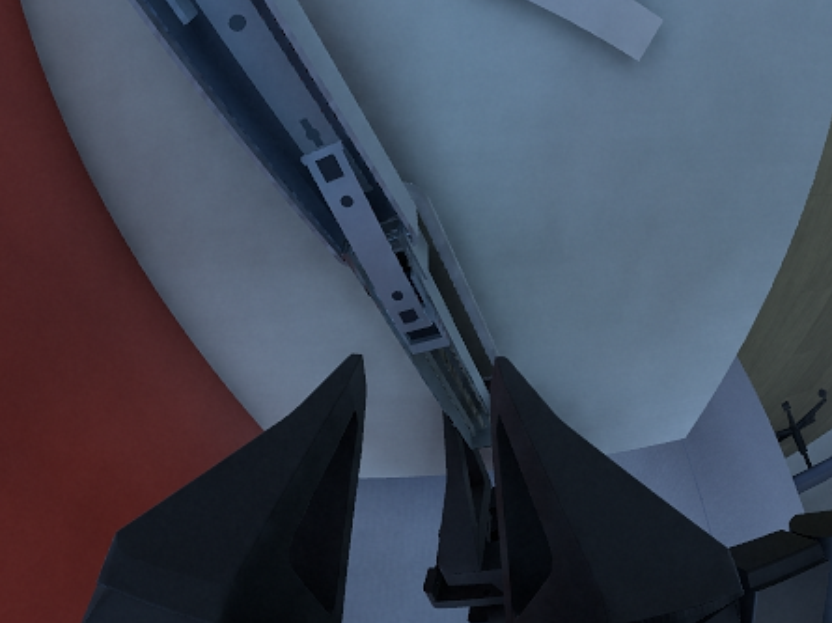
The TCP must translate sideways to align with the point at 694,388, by 0.141 m right.
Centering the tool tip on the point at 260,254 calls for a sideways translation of 0.058 m left.
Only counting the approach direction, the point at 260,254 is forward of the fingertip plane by 0.039 m.
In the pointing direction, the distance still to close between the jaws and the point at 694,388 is 0.060 m.
